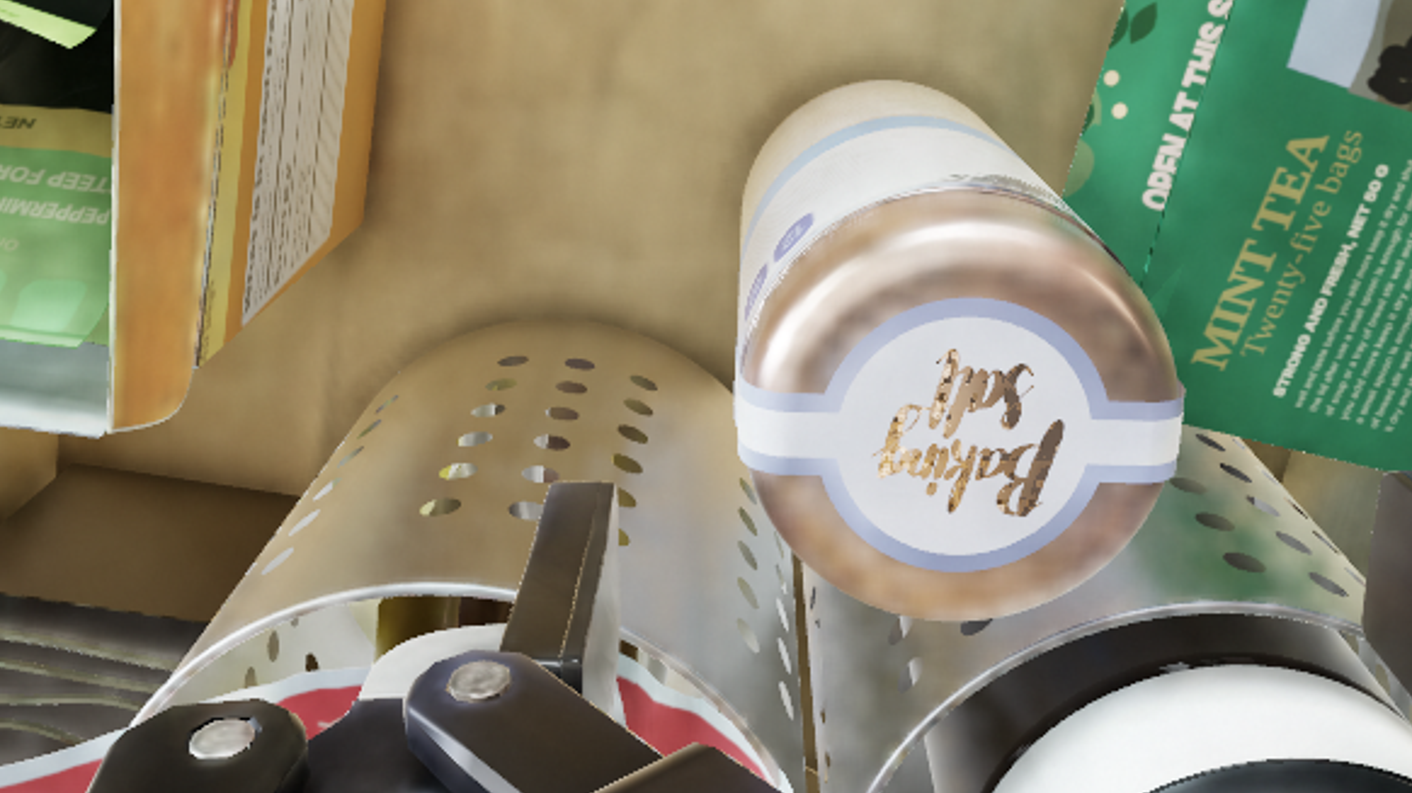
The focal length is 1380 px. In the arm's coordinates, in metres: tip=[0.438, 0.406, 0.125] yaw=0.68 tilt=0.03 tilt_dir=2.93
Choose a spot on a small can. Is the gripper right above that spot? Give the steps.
Small can: at (976, 437)
Going straight down, the gripper lands at: (944, 413)
Gap right in the picture ≈ 0.005 m
Gap up in the picture ≈ -0.004 m
Picture right, in the arm's axes = (cos(yaw), sin(yaw)) = (cos(0.68), sin(0.68)) = (0.778, 0.629)
Picture up, in the arm's axes = (-sin(yaw), cos(yaw)) = (-0.629, 0.778)
Move = gap right × picture right + gap up × picture up = 0.005 × (0.778, 0.629) + (-0.004) × (-0.629, 0.778) = (0.006, 0.000) m
Target = tip + move = (0.438, 0.406) + (0.006, 0.000) = (0.444, 0.406) m
Distance to move = √(0.006² + 0.000²) = 0.006 m
Lined up (within 0.02 m)? 0.006 < 0.02, so yes
